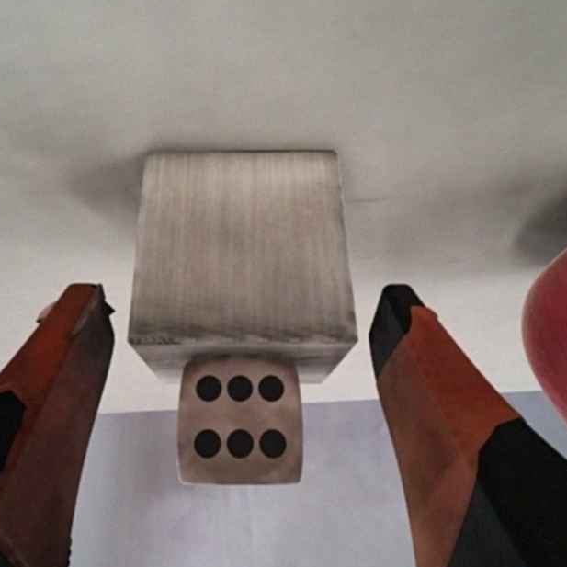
Q: is the die thinner than 0.05 metres across
Yes or no?
A: yes
Q: In three-dimensional space, how far apart are the plain wooden cube @ x=203, y=247 and the die @ x=242, y=402? In m, please.
A: ~0.035 metres
